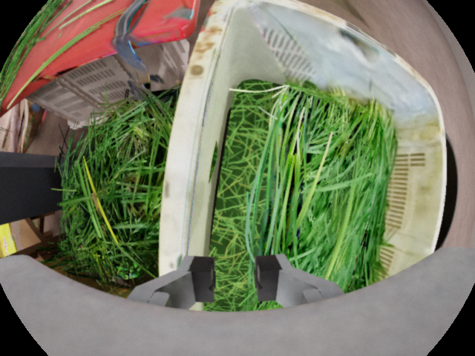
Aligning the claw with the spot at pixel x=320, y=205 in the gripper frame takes 175 mm right and 22 mm down.
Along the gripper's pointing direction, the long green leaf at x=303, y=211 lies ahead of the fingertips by 232 mm.
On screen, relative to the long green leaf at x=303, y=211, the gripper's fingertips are lower.
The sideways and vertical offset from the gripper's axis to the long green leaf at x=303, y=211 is 135 mm right and 31 mm down.
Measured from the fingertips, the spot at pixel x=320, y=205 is 295 mm away.
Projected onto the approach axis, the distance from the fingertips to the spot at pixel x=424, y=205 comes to 119 mm.
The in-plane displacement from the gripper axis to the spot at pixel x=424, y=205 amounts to 380 mm right and 16 mm down.
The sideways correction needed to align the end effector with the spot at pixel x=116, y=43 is 125 mm left.
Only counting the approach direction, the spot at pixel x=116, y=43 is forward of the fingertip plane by 49 mm.
